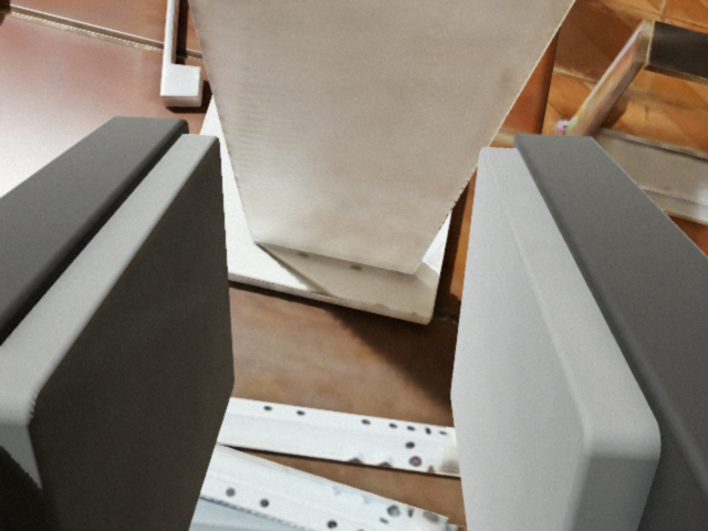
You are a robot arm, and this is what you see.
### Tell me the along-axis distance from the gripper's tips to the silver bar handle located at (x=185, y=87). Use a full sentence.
The remaining forward travel before the fingers are even with the silver bar handle located at (x=185, y=87) is 377 mm.

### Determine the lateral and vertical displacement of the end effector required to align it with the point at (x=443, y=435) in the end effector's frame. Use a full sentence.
Relative to where the gripper currently aims, the point at (x=443, y=435) lies 41 mm right and 238 mm down.

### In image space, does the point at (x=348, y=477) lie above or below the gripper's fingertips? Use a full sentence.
The point at (x=348, y=477) appears below the gripper's fingertips in the photo.

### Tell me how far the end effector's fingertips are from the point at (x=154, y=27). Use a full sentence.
Measured at the fingertips, my distance to the point at (x=154, y=27) is 450 mm.

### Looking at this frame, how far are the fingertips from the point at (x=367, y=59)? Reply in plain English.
Straight-line range from the fingertips to the point at (x=367, y=59): 138 mm.

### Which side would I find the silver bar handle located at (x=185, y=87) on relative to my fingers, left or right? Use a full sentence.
For alignment with the silver bar handle located at (x=185, y=87), the direction of travel is left.

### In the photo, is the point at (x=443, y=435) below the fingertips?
Yes.

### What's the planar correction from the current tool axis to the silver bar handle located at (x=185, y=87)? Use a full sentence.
The sideways and vertical offset from the gripper's axis to the silver bar handle located at (x=185, y=87) is 121 mm left and 75 mm down.

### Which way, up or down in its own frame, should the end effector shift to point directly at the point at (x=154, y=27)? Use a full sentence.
In gripper coordinates, the vertical direction toward the point at (x=154, y=27) is down.

